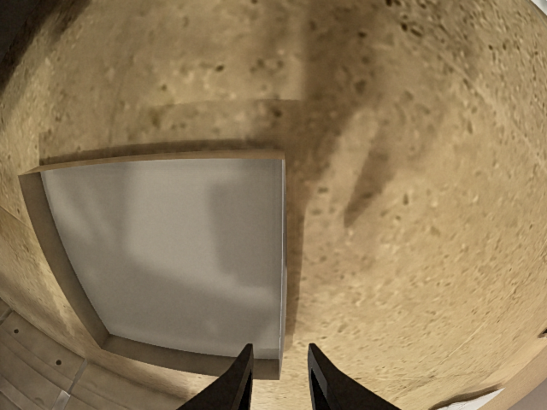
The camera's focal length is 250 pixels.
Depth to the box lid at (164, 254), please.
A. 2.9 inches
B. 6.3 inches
B. 6.3 inches

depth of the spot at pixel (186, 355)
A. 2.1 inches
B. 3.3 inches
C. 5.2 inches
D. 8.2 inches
D. 8.2 inches

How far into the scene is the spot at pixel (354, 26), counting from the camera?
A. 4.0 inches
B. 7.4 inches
A. 4.0 inches

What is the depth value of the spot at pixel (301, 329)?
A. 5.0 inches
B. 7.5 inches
B. 7.5 inches

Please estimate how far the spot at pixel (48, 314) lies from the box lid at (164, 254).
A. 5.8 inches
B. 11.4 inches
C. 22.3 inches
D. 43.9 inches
B. 11.4 inches

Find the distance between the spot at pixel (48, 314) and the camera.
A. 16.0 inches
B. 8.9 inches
B. 8.9 inches

